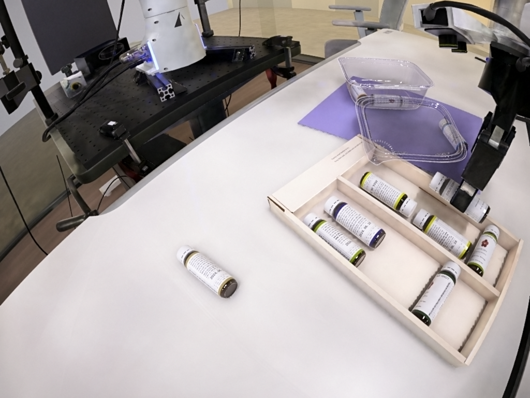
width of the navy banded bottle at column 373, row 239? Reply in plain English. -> For the navy banded bottle at column 373, row 239, the width is 2.4 centimetres.
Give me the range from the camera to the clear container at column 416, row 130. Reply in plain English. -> The distance from the camera to the clear container at column 416, row 130 comes out to 35.4 centimetres.
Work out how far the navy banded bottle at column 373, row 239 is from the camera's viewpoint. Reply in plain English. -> From where the picture was taken, the navy banded bottle at column 373, row 239 is about 26.6 centimetres away.
